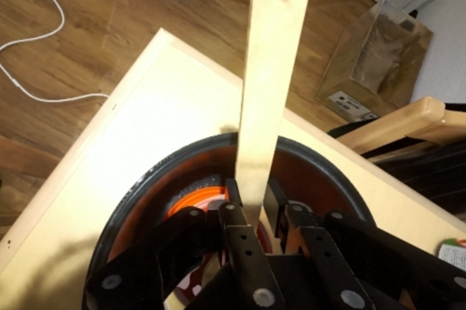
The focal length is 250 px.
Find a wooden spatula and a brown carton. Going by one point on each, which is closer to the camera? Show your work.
Wooden spatula: pixel (277, 58), depth ~ 12.3 cm
Brown carton: pixel (359, 72), depth ~ 120.8 cm
Compare the depths: 12.3 < 120.8
Closer to the camera: wooden spatula
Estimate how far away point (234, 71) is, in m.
1.25
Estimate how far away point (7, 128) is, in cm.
96.9
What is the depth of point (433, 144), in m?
0.41
